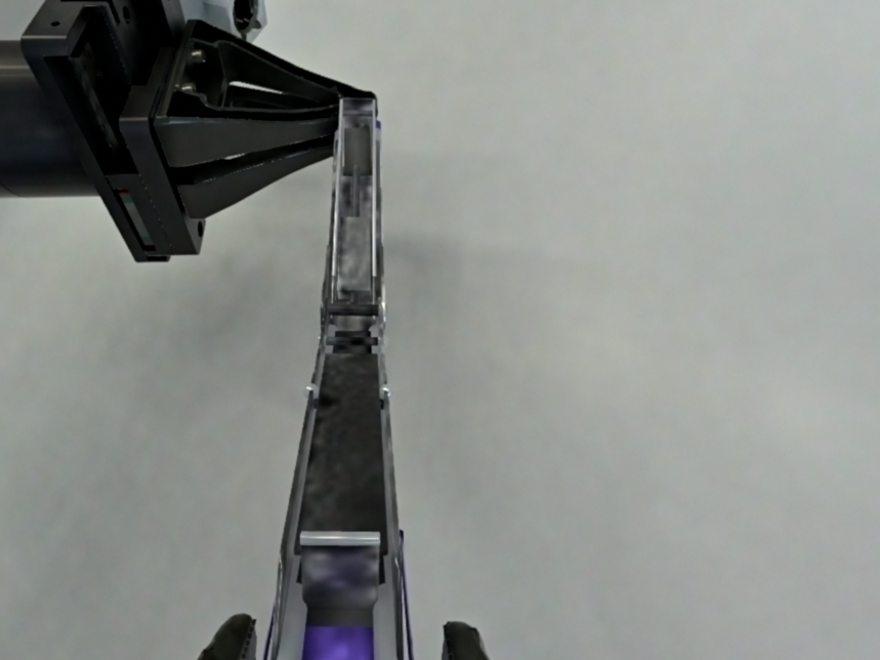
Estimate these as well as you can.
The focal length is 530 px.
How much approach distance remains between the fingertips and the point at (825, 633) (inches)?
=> The remaining forward travel before the fingers are even with the point at (825, 633) is 1.2 in.
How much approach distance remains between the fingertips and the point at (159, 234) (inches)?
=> The remaining forward travel before the fingers are even with the point at (159, 234) is 5.3 in.
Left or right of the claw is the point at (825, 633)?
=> Relative to my fingers, the point at (825, 633) is on my right.
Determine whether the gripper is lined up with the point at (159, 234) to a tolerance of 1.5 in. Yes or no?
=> No
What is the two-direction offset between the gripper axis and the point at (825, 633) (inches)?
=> The in-plane displacement from the gripper axis to the point at (825, 633) amounts to 4.3 in right and 1.4 in down.
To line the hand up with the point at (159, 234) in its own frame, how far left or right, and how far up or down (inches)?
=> The alignment correction needed for the point at (159, 234) in the end effector's frame is 3.1 in left and 1.2 in up.
